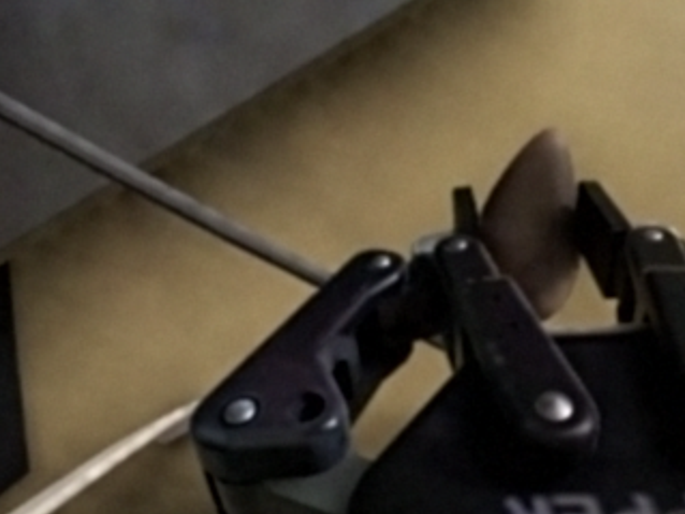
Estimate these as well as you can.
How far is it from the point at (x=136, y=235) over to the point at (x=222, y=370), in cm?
They're about 6.7 cm apart.

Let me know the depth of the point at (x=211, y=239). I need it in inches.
That's 9.2 in.

